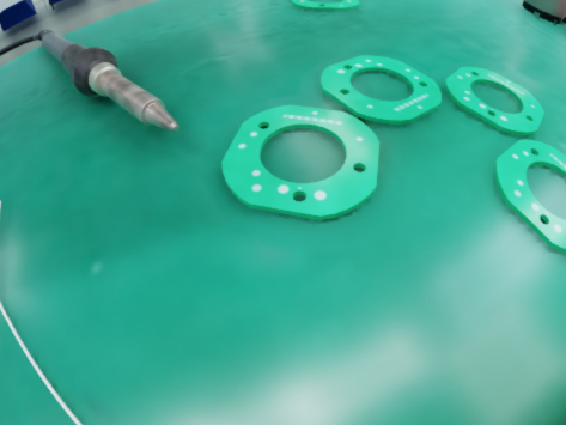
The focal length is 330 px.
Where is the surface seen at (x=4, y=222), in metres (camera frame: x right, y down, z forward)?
(-0.090, 0.005, 0.080)

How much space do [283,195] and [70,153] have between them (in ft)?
0.255

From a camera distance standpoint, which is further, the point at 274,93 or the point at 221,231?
the point at 274,93

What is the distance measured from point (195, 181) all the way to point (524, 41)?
208mm

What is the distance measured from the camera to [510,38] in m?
0.147

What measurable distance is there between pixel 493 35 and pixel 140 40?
0.204 meters

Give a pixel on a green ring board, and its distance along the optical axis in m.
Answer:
[516,183], 0.076 m

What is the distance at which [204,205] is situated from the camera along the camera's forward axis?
0.081 meters

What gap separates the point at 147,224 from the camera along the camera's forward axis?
0.255 feet

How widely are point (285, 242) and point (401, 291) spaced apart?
0.090 ft

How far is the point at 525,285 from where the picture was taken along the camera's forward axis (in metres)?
0.062

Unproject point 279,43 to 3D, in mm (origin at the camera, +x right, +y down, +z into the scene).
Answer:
(-2, -75, 134)

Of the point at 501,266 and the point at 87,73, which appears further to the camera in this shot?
the point at 87,73

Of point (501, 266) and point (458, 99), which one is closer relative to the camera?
point (501, 266)

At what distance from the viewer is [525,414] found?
45 mm

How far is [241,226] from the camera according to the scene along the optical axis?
0.076 metres

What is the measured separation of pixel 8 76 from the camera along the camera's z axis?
0.153m

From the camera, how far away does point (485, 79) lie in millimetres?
110
